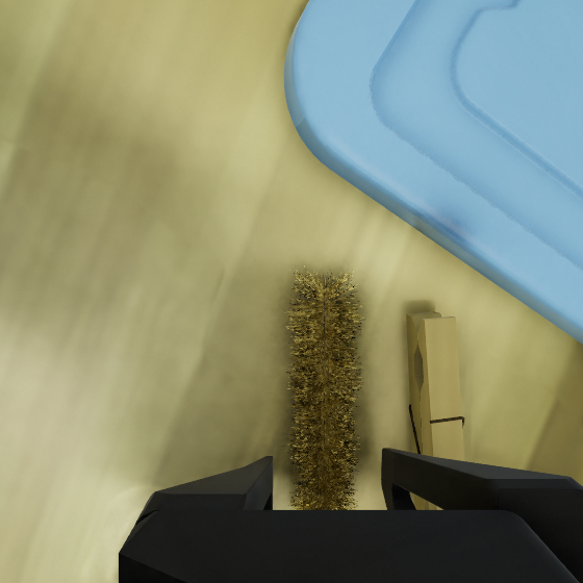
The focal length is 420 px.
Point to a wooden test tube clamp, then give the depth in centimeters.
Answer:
[425, 390], 15.1 centimeters

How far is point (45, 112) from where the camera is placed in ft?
0.447

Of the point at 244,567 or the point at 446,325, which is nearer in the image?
the point at 244,567

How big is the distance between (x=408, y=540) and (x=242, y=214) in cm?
11.1

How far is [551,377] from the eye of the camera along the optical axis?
174 millimetres

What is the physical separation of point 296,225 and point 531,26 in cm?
10.6

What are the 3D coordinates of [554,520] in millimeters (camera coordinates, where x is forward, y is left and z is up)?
(78, -48, -42)

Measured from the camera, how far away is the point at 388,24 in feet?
0.453

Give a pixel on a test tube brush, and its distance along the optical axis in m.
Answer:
(327, 481), 0.151 m

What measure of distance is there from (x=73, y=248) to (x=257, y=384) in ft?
0.260

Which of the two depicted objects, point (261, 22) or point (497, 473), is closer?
point (497, 473)

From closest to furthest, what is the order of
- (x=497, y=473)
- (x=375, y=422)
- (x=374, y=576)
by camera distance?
(x=374, y=576) → (x=497, y=473) → (x=375, y=422)

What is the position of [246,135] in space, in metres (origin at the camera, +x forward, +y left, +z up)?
(0.147, 0.016, 0.054)

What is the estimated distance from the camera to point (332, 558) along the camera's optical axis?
0.067 m

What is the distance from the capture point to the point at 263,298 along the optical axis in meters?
0.153

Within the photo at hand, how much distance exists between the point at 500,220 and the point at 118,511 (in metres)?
0.171

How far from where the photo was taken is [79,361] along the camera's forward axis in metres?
0.144

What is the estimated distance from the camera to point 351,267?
0.515 ft

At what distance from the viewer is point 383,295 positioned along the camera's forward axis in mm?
160
